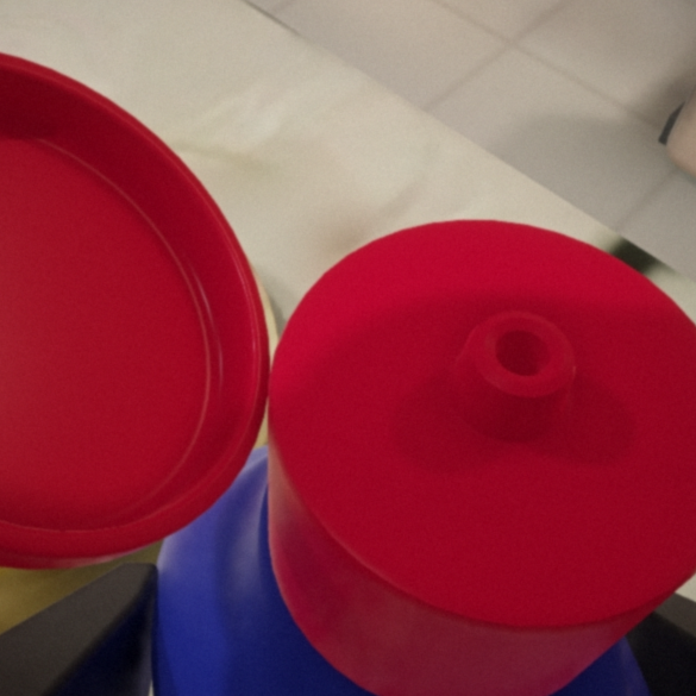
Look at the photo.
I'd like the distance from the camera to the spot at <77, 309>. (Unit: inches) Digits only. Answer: 1.8
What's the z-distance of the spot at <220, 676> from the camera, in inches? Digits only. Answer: 3.0
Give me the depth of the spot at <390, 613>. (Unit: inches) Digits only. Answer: 1.7
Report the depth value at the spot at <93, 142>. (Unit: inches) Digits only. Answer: 2.0
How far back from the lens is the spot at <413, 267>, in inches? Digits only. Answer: 2.1
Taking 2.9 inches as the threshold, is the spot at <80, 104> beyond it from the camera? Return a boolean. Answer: false
